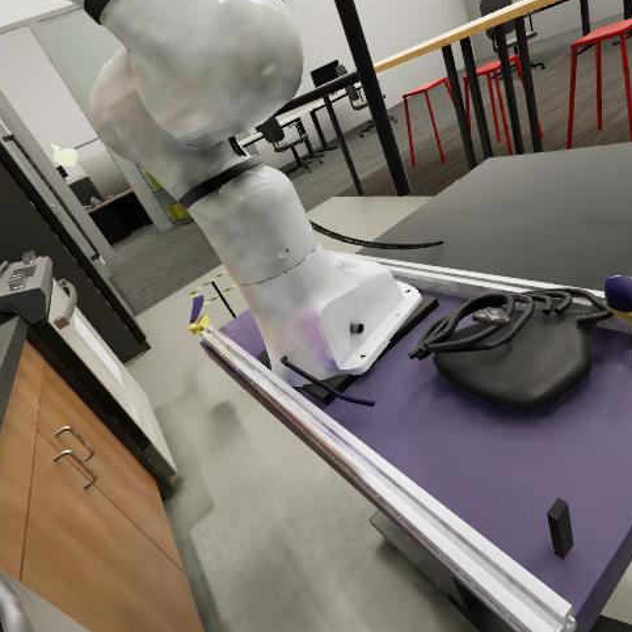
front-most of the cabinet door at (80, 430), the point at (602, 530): point at (602, 530)
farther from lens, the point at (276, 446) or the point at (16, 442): point at (276, 446)
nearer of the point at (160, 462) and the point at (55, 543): point at (55, 543)
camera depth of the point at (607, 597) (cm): 26
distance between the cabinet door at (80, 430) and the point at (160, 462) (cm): 48
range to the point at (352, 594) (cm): 106
